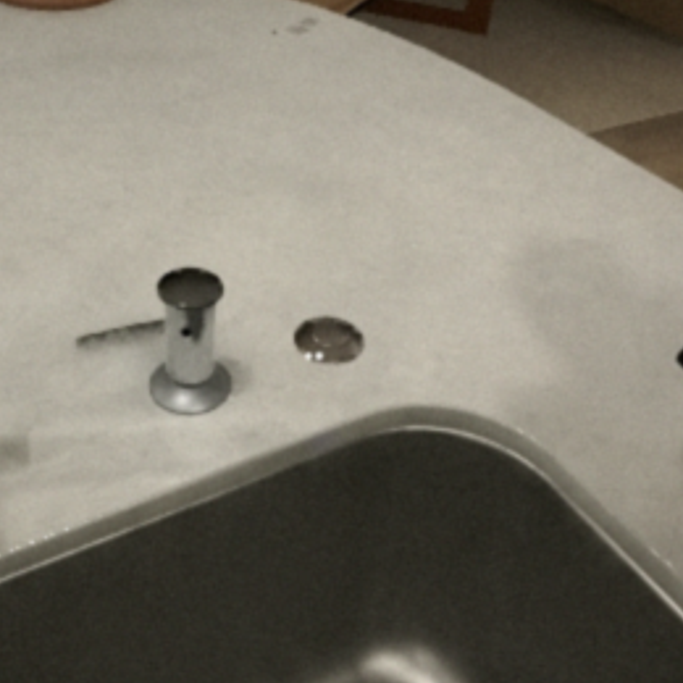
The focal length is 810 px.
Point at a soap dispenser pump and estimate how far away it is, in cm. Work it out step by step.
Location: (203, 400)
Opposite edges: (150, 390), (230, 386)
Size in the image = √((230 − 150)² + (390 − 386)²) = 80 px
Physical size ≈ 4.9 cm
Distance = focal length × physical size / size in the image = 810 × 4.9 / 80 = 49.6 cm
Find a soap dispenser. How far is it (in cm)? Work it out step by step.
Location: (193, 361)
Opposite edges: (190, 268), (190, 383)
Size in the image = 383 − 268 = 115 px
Physical size ≈ 7.1 cm
Distance = focal length × physical size / size in the image = 810 × 7.1 / 115 = 50.0 cm
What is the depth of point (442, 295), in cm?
60.2
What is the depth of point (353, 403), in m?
0.506
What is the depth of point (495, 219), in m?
0.695
